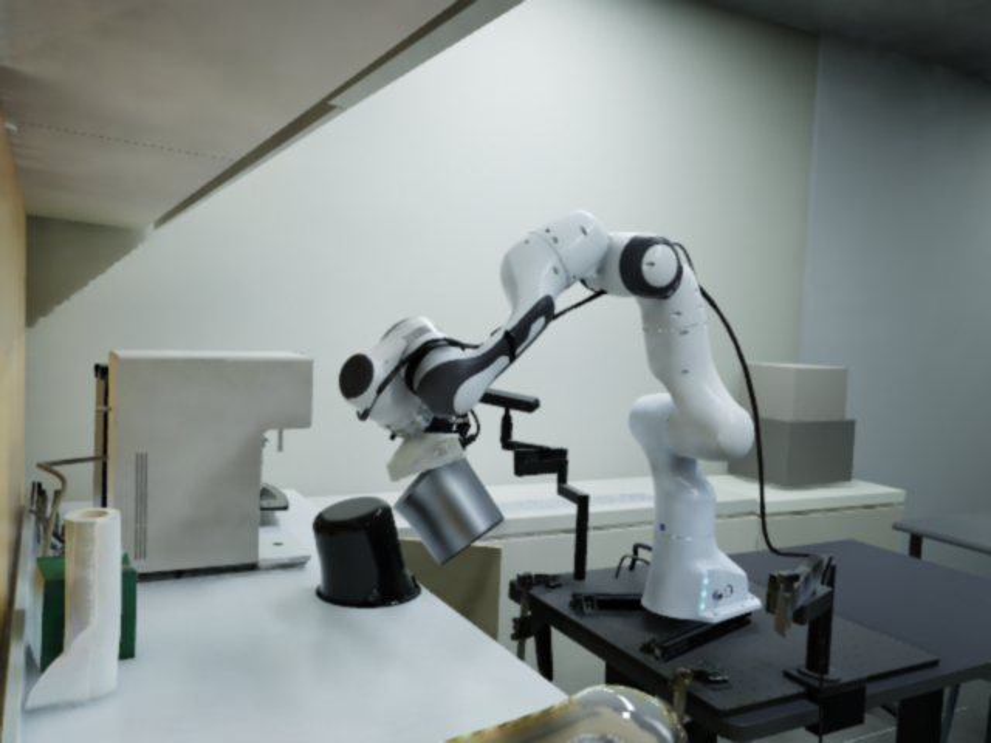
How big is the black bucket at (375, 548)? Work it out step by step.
Real span ≈ 18.1 cm
Opposite edges: (363, 497), (369, 608)
Span in pixels = sqrt((369 - 363)^2 + (608 - 497)^2) = 111 px
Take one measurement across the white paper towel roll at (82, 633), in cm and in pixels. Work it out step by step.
Real span ≈ 22.8 cm
Opposite edges: (67, 705), (111, 508)
Span in pixels = sqrt((111 - 67)^2 + (705 - 508)^2) = 202 px
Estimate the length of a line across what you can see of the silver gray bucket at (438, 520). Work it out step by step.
Real span ≈ 14.6 cm
Opposite edges: (414, 531), (482, 483)
Span in pixels = sqrt((482 - 414)^2 + (531 - 483)^2) = 83 px
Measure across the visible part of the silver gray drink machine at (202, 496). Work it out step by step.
Real span ≈ 38.8 cm
Opposite edges: (202, 575), (204, 351)
Span in pixels = sqrt((204 - 202)^2 + (575 - 351)^2) = 224 px
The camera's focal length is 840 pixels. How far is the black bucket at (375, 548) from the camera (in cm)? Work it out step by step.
Depth = focal length * real span / span in pixels = 840 * 18.1 / 111 = 137.0 cm
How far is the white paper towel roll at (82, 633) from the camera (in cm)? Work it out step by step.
Depth = focal length * real span / span in pixels = 840 * 22.8 / 202 = 94.8 cm
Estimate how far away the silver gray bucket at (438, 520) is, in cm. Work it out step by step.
Depth = focal length * real span / span in pixels = 840 * 14.6 / 83 = 147.8 cm
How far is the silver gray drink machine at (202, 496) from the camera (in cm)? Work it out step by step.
Depth = focal length * real span / span in pixels = 840 * 38.8 / 224 = 145.5 cm
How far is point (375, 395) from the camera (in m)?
1.215
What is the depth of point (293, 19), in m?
0.623
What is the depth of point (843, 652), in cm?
144.2
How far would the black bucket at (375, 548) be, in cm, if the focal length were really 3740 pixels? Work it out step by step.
Depth = focal length * real span / span in pixels = 3740 * 18.1 / 111 = 609.9 cm
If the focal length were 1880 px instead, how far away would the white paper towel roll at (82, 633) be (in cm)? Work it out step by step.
Depth = focal length * real span / span in pixels = 1880 * 22.8 / 202 = 212.2 cm
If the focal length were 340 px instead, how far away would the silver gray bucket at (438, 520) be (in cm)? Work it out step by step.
Depth = focal length * real span / span in pixels = 340 * 14.6 / 83 = 59.8 cm
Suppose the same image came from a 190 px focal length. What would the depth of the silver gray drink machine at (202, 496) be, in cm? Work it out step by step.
Depth = focal length * real span / span in pixels = 190 * 38.8 / 224 = 32.9 cm
